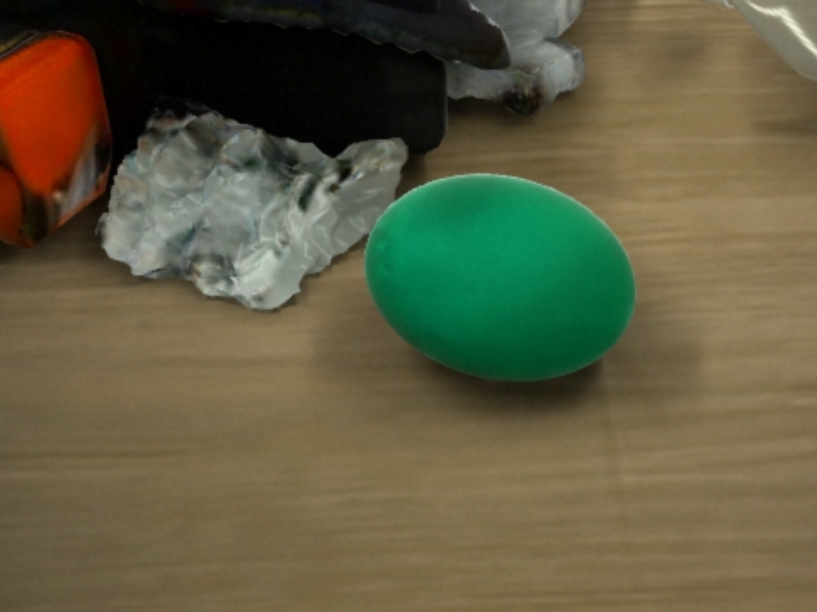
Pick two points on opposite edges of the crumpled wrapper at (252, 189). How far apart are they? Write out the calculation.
True span ~ 4.8 cm
Edges: (232, 297), (264, 131)
Apparent span = sqrt((264 - 232)**2 + (297 - 131)**2) = 169 px
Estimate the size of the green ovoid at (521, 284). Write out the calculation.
True span ~ 7.2 cm
Edges: (369, 234), (629, 320)
Apparent span = sqrt((629 - 369)**2 + (320 - 234)**2) = 274 px
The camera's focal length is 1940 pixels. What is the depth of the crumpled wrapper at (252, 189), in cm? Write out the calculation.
Depth = focal length * true span / apparent span = 1940 * 4.8 / 169 = 55.1 cm
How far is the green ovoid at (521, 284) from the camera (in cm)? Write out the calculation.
Depth = focal length * true span / apparent span = 1940 * 7.2 / 274 = 51.0 cm
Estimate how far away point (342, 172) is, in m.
0.552
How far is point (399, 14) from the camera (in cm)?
55.1
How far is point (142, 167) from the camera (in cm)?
54.9
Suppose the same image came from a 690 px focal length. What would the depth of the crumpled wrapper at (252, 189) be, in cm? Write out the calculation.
Depth = focal length * true span / apparent span = 690 * 4.8 / 169 = 19.6 cm
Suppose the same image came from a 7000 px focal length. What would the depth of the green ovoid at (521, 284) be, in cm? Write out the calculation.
Depth = focal length * true span / apparent span = 7000 * 7.2 / 274 = 183.9 cm
